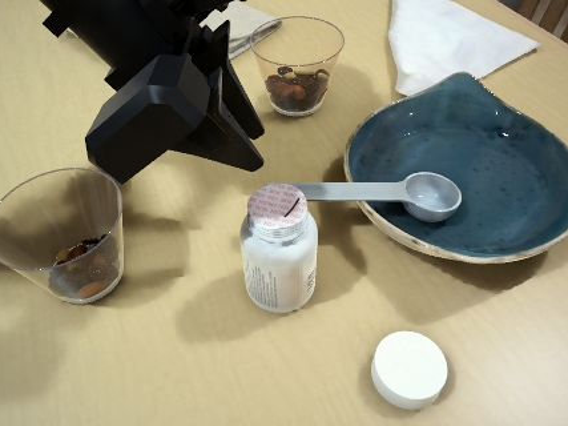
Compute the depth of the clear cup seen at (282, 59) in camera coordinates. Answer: 19.9 inches
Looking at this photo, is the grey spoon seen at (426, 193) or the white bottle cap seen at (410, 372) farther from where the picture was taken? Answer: The grey spoon
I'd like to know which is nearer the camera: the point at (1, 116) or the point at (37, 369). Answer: The point at (37, 369)
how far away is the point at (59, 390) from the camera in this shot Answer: 12.1 inches
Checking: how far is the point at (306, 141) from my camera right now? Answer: 18.2 inches
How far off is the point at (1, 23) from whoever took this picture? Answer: 24.8 inches
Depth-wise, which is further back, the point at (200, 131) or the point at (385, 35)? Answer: The point at (385, 35)
